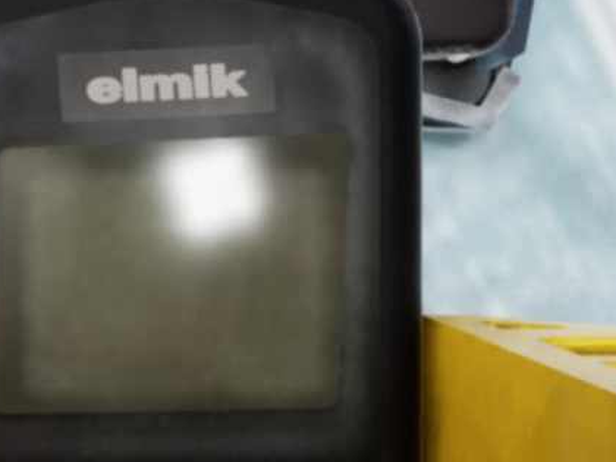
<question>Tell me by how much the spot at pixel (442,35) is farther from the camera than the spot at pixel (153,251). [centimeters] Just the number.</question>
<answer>7.3</answer>
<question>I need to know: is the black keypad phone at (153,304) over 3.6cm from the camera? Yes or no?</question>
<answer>yes</answer>
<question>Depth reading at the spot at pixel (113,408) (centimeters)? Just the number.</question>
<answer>8.7</answer>
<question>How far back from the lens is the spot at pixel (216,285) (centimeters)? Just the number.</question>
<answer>8.8</answer>
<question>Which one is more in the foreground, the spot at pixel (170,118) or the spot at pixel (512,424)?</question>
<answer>spot at pixel (512,424)</answer>
